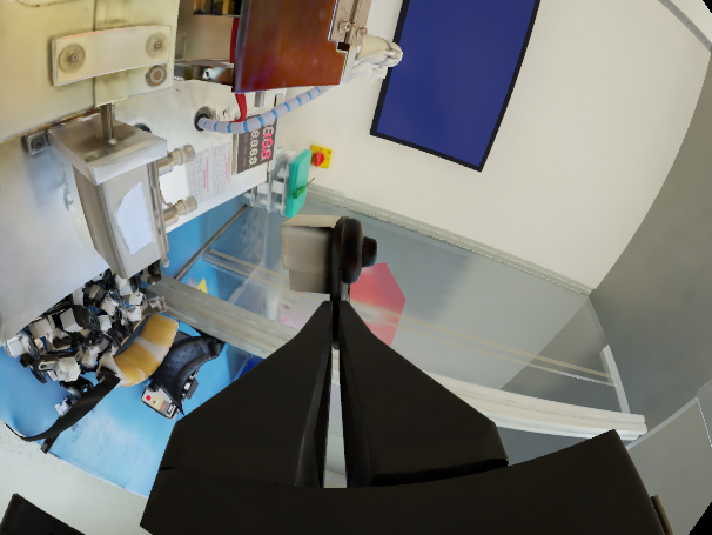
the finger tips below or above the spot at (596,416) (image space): Above.
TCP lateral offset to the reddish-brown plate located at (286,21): Left 2 cm.
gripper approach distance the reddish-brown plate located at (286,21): 5 cm.
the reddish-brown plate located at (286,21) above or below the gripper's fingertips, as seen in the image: Above.
